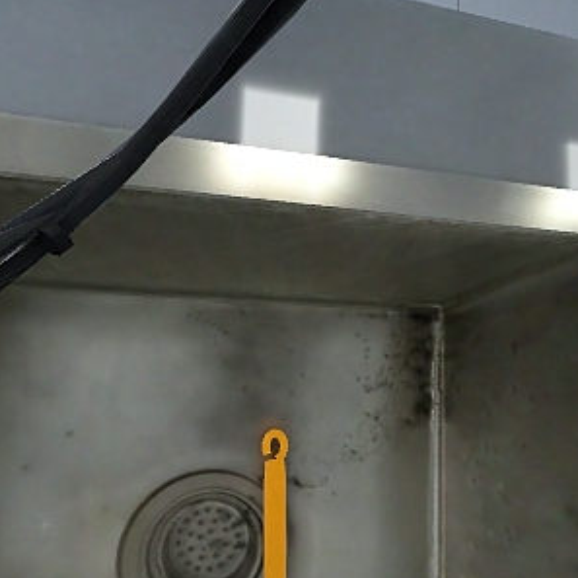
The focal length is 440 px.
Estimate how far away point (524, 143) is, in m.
0.207
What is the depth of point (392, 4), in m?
0.198
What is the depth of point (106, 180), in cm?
10.2
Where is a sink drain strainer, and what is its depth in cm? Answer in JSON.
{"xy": [195, 534], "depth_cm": 32.8}
